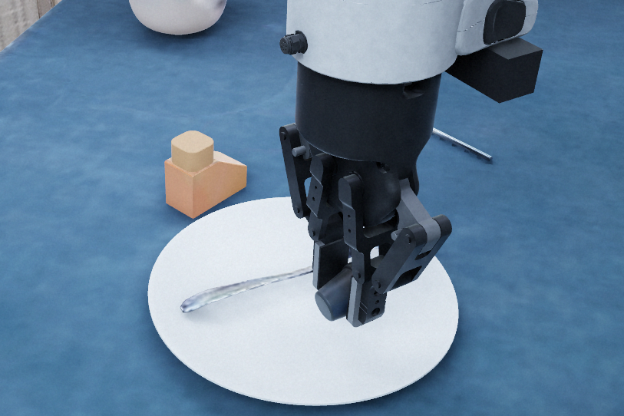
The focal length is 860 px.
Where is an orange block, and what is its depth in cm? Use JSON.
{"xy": [199, 181], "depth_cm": 64.7}
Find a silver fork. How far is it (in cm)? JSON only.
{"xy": [227, 289], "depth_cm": 56.7}
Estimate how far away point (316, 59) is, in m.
0.411
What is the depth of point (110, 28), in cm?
94.1
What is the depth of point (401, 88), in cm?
41.7
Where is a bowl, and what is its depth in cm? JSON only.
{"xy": [166, 8], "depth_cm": 88.0}
